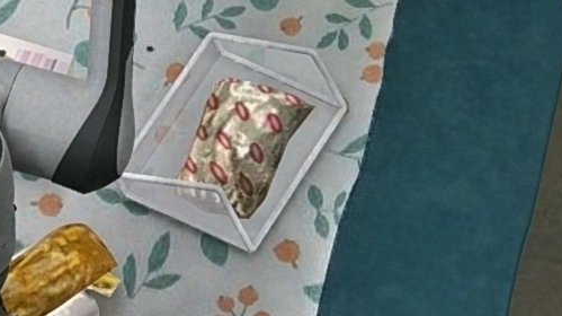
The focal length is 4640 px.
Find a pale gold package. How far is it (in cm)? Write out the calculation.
Position in the image: (246, 167)
Opposite edges: (200, 120), (279, 163)
Size in pixels = √((279 − 200)² + (163 − 120)²) = 90 px
Actual size ≈ 9.1 cm
Distance = focal length × actual size ÷ size in pixels = 4640 × 9.1 ÷ 90 = 469.2 cm
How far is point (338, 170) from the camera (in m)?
4.61
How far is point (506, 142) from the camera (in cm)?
463.3
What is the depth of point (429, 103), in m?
4.65
